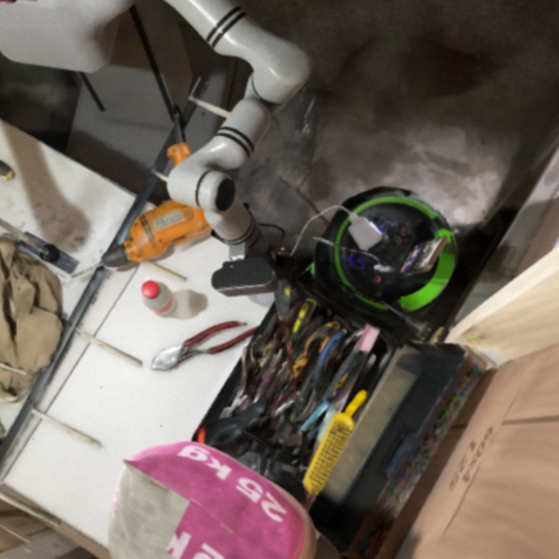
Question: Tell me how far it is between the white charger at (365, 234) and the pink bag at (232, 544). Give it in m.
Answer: 0.72 m

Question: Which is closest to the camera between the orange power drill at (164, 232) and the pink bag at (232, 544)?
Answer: the pink bag

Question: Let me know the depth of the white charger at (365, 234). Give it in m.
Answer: 1.45 m

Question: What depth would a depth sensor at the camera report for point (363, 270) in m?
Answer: 1.45 m

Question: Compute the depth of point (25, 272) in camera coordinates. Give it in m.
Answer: 1.46 m

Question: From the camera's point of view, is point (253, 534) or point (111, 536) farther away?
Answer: point (111, 536)

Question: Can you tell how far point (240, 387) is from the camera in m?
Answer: 1.35 m

